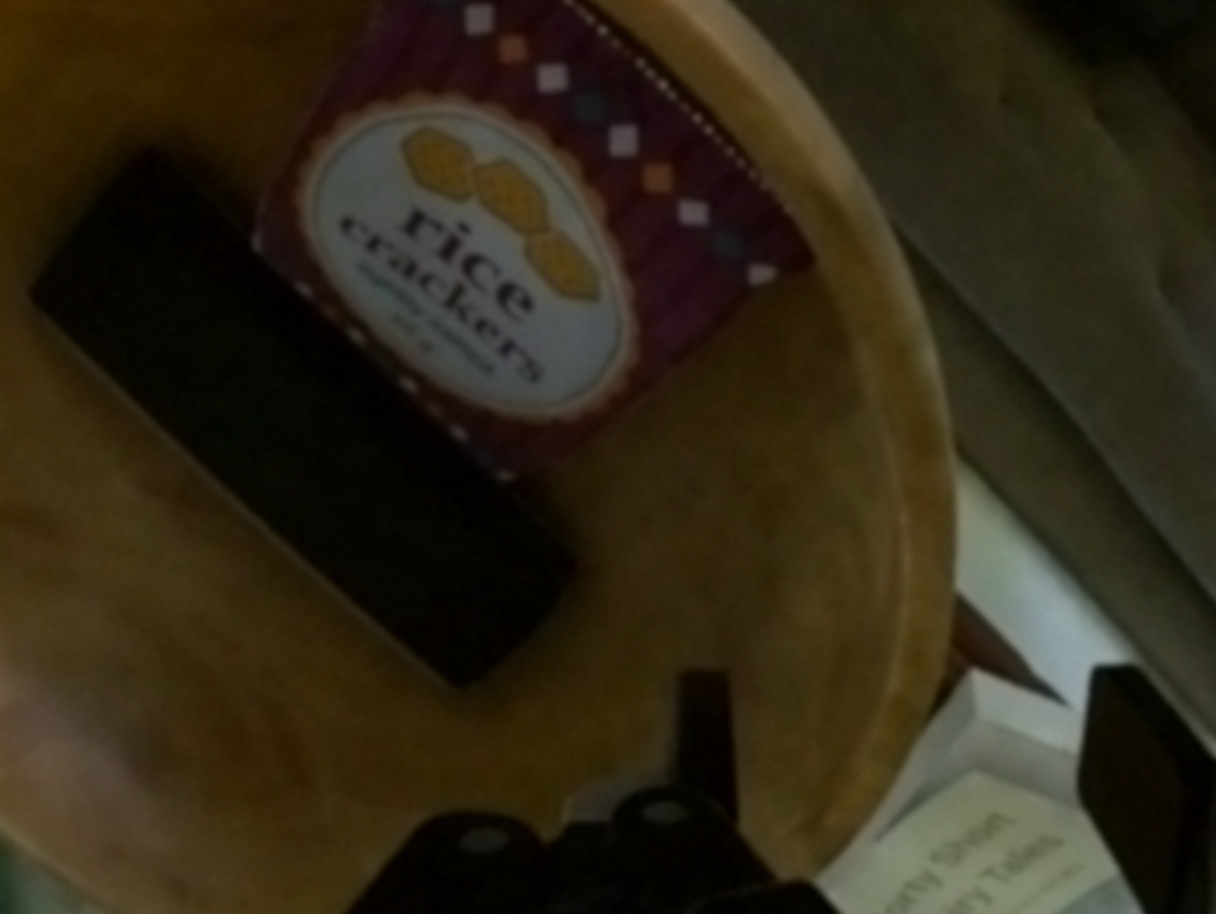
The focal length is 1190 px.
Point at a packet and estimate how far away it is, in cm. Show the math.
Pixel: (466, 169)
Edge pixels: (344, 60), (676, 370)
Apparent span = sqrt((676 - 344)**2 + (370 - 60)**2) = 454 px
Actual span ~ 8.2 cm
Depth = focal length * actual span / apparent span = 1190 * 8.2 / 454 = 21.5 cm
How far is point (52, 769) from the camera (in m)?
0.30
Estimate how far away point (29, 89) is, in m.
0.24
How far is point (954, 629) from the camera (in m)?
0.37
